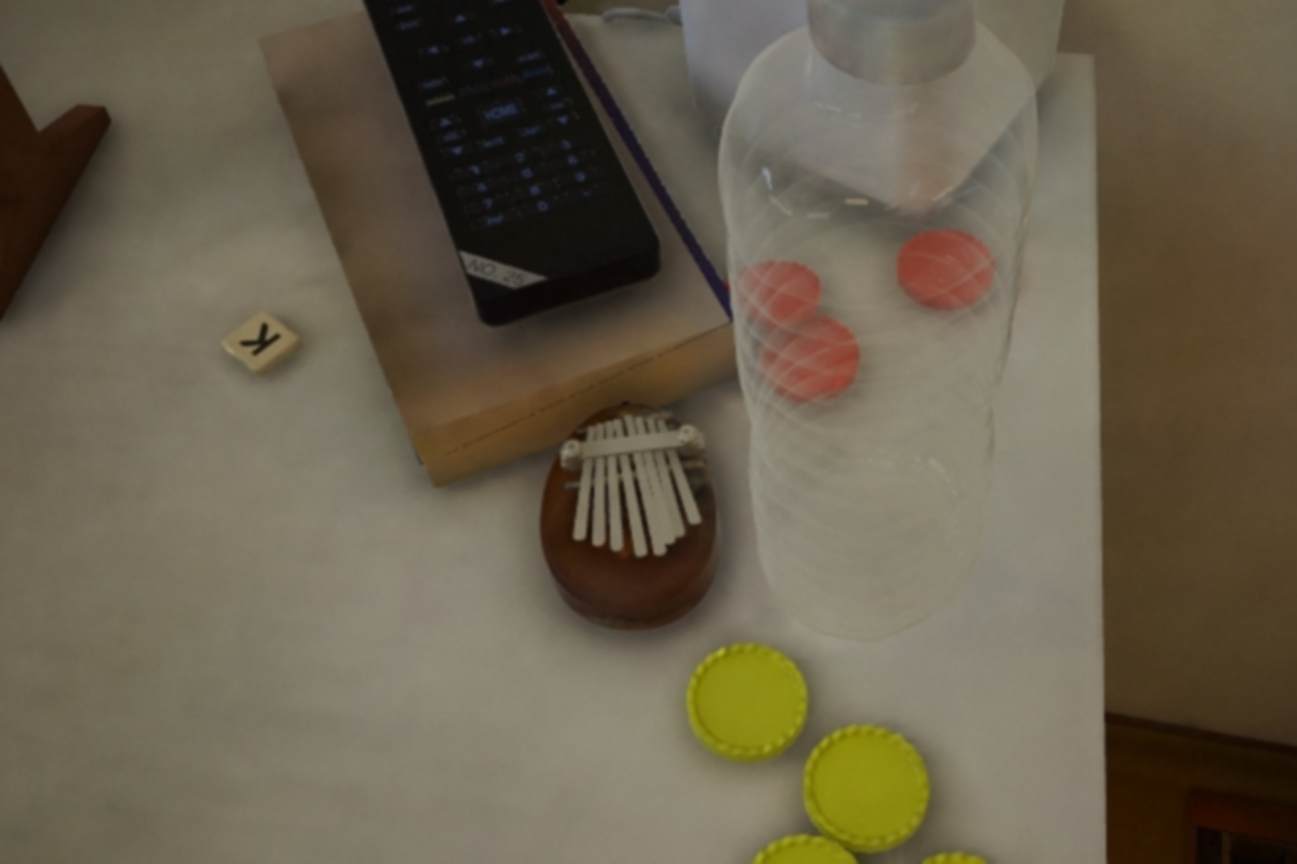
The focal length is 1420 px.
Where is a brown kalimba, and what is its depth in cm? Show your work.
Position in the image: (599, 514)
Edge pixels: (539, 532), (716, 502)
Size in pixels = sqrt((716 - 539)**2 + (532 - 502)**2) = 180 px
True size ~ 4.9 cm
Distance = focal length * true size / size in pixels = 1420 * 4.9 / 180 = 38.7 cm
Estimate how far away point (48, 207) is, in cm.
48.3
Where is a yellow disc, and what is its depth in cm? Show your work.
Position in the image: (756, 719)
Edge pixels: (686, 703), (806, 703)
Size in pixels = 806 - 686 = 120 px
True size ~ 3.1 cm
Distance = focal length * true size / size in pixels = 1420 * 3.1 / 120 = 36.7 cm
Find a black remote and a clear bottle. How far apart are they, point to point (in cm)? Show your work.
Black remote: pixel (477, 83), depth ~ 44.7 cm
Clear bottle: pixel (849, 449), depth ~ 30.5 cm
Gap in the image plane ~ 15.1 cm
Depth gap = 44.7 - 30.5 = 14.2 cm
Straight-line distance = sqrt(gap in the image plane**2 + depth gap**2) = sqrt(15.1**2 + 14.2**2) = 20.7 cm
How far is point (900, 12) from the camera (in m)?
0.236
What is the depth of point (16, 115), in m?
0.460
